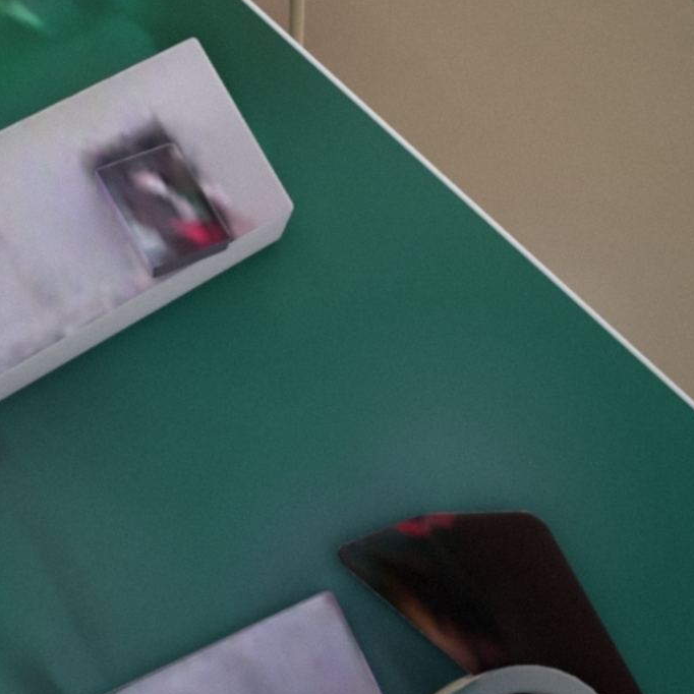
Prompt: For the log: distance between the flat rectangular block at 10,274 and the spot at 103,101?
Response: ~10.9 cm

Prompt: How far is the small dark rectangle at 167,236 to the spot at 476,642?
Response: ~25.5 cm

Prompt: Find the distance between the small dark rectangle at 167,236 and the camera.
Response: ~53.0 cm

Prompt: Distance of the flat rectangular block at 10,274 from the lens?
Response: ~52.8 cm

Prompt: Estimate depth: the spot at 183,677.
Response: ~51.4 cm

Prompt: Depth to the spot at 9,179, please.
Response: ~54.4 cm

Prompt: I want to know how far the spot at 183,677 is from the spot at 541,679.
Response: ~17.3 cm

